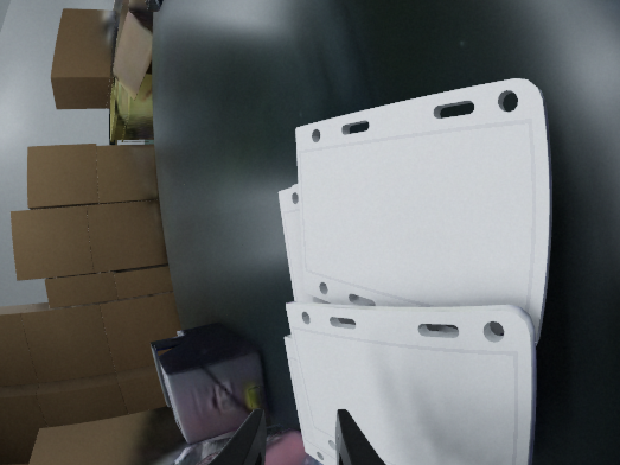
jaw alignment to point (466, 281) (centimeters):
right 6.5; up 3.6
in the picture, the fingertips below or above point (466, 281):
below
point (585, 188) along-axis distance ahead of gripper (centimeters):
5.1
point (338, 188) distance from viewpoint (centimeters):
17.6
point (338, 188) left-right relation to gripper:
right
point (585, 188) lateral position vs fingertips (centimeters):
right 14.6
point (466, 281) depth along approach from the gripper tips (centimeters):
3.2
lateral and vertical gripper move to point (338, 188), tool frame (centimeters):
right 1.9; up 6.2
